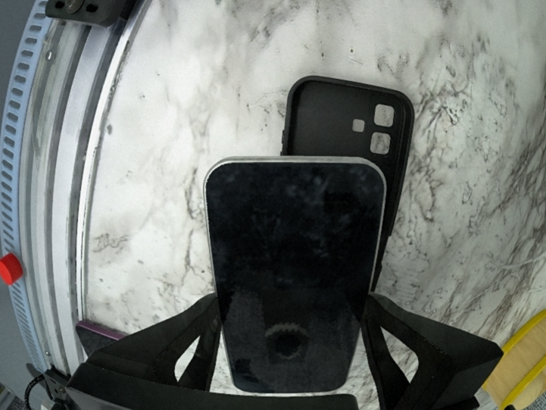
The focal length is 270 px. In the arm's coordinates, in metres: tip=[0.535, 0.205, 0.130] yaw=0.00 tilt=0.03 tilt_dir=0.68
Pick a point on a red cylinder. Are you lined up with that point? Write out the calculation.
Red cylinder: at (14, 272)
Going straight down, the gripper lands at: (287, 257)
Error right in the image ~ -0.268 m
Error up in the image ~ -0.034 m
Image right, in the arm's axes = (cos(yaw), sin(yaw)) = (cos(0.00), sin(0.00)) = (1.000, 0.000)
Image up, in the arm's axes = (-sin(yaw), cos(yaw)) = (0.000, 1.000)
Move = error right * image right + error up * image up = -0.268 * (1.000, 0.000) + (-0.034) * (0.000, 1.000) = (-0.268, -0.034) m
Target = tip + move = (0.535, 0.205) + (-0.268, -0.034) = (0.267, 0.171) m
Length of the move = sqrt((-0.268)**2 + (-0.034)**2) = 0.270 m
Lined up (within 0.02 m)? 0.270 >= 0.02, so no
